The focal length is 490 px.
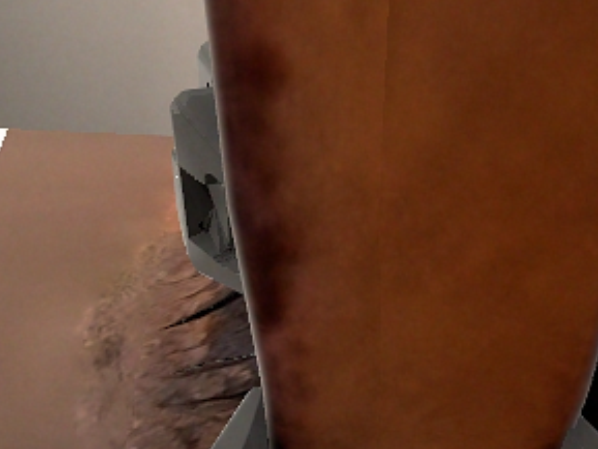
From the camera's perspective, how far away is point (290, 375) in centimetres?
9.2

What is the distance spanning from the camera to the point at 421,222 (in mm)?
73

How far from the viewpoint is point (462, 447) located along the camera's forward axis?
9.2 cm

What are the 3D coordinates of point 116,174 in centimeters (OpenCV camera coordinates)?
(-32.8, -8.3, 98.3)

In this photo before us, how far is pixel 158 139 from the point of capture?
1134mm

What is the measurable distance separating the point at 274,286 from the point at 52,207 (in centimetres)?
87.3

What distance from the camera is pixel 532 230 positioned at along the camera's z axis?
7.0 cm

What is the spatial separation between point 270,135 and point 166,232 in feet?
2.623

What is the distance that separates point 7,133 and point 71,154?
0.463ft

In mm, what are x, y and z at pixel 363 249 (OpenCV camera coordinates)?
(11, 4, 77)

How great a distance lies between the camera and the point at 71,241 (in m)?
0.796

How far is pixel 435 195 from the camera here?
0.233 ft

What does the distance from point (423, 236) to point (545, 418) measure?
0.151ft

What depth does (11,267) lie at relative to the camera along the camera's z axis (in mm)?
730

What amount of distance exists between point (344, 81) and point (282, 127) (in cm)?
1.1

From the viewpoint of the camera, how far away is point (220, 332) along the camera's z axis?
24.50 inches

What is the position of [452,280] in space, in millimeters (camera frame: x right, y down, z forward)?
(26, 9, 76)
